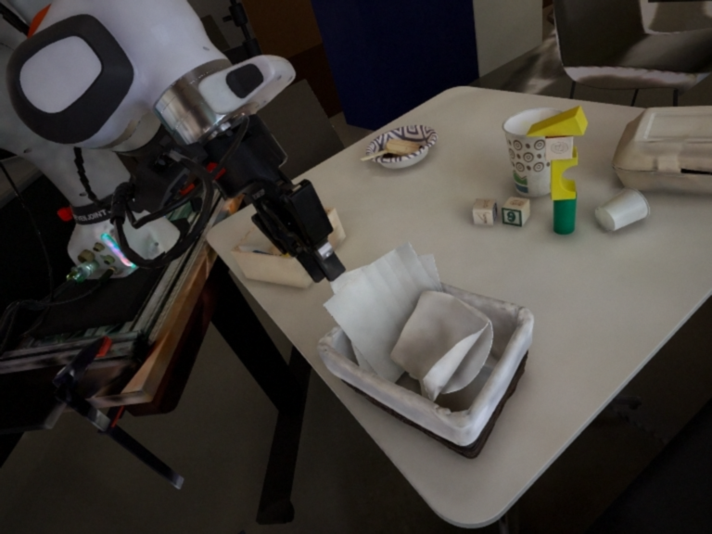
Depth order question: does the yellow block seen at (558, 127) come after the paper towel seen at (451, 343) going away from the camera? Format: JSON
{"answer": true}
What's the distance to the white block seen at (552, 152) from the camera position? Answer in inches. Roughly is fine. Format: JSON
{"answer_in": 20}
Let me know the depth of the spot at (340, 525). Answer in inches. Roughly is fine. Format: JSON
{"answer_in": 42}
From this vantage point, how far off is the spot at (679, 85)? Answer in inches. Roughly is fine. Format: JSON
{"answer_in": 52}
